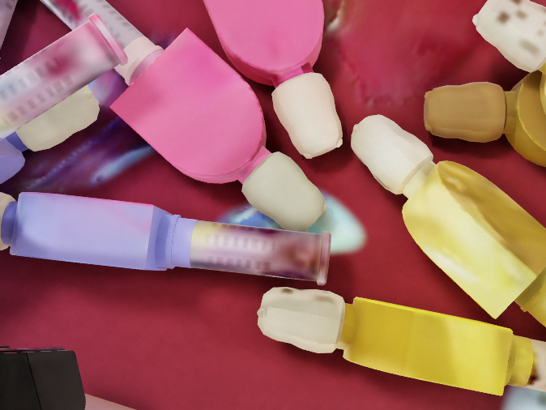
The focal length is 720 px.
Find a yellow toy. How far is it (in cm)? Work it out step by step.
Pixel: (355, 333)
Opposite edges: (434, 382), (448, 315)
Apparent span = sqrt((448 - 434)**2 + (382 - 315)**2) = 68 px
Real span ~ 2.7 cm
Depth = focal length * real span / apparent span = 720 * 2.7 / 68 = 28.6 cm
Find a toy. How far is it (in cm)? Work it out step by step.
Pixel: (19, 96)
Opposite edges: (36, 53), (64, 99)
Apparent span = sqrt((64 - 36)**2 + (99 - 53)**2) = 54 px
Real span ~ 2.0 cm
Depth = focal length * real span / apparent span = 720 * 2.0 / 54 = 26.7 cm
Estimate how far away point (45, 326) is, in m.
0.331
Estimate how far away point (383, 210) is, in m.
0.341
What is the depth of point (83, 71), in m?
0.283
